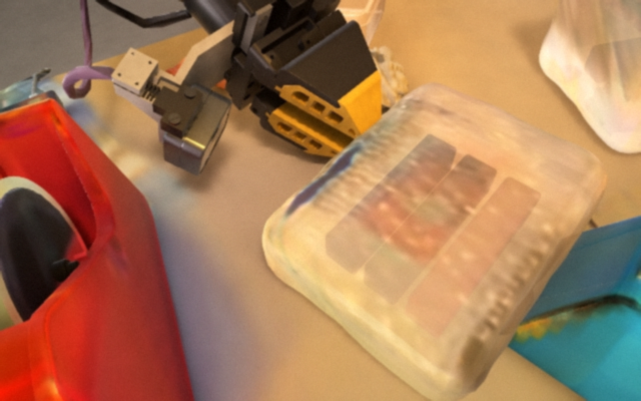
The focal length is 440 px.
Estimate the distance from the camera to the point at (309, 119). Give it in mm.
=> About 289mm.
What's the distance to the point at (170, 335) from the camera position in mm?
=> Maybe 234mm.
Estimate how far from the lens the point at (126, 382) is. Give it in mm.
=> It's 168mm away.
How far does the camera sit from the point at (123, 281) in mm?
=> About 208mm.
